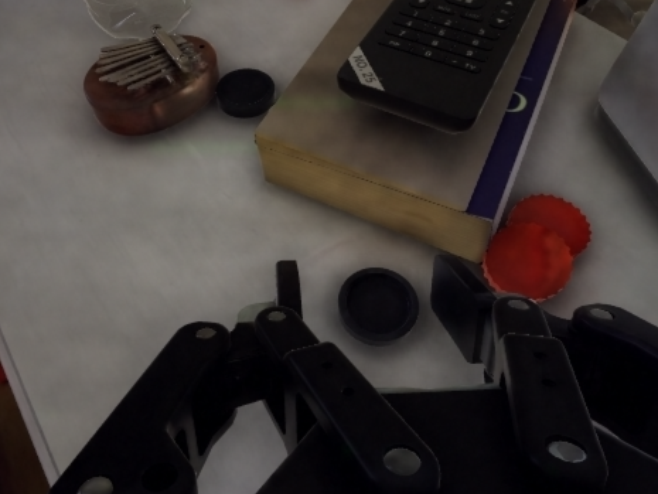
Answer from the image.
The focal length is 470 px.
Range to the black remote seen at (425, 68)?
Estimated at 0.188m.
The spot at (214, 459) and the spot at (378, 197): which of them is farther from the lens?
The more distant is the spot at (378, 197).
Okay, the red chip seen at (522, 269) versus the spot at (256, 397): which one's closer to the camera?
The spot at (256, 397), by the look of it.
Estimate the distance from the camera to the spot at (38, 256).
That's 0.196m.
What depth would a depth sensor at the camera report for the spot at (552, 452)?
Roughly 0.076m.
The spot at (486, 487) or the spot at (136, 180): which one is farther away from the camera?
The spot at (136, 180) sits farther back.
